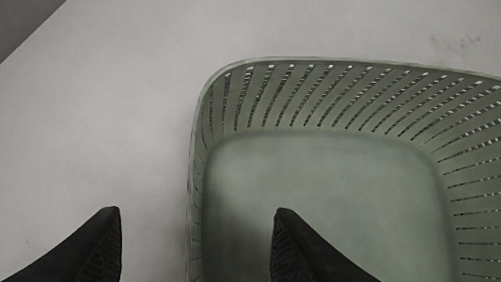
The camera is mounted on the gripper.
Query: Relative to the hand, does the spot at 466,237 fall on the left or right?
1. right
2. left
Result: 1. right
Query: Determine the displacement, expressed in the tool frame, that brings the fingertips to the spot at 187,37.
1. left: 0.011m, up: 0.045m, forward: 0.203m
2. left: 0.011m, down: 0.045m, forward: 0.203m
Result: 1. left: 0.011m, up: 0.045m, forward: 0.203m
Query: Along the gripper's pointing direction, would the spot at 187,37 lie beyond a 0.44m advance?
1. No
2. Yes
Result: 1. No
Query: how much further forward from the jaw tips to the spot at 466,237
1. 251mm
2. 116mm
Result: 2. 116mm
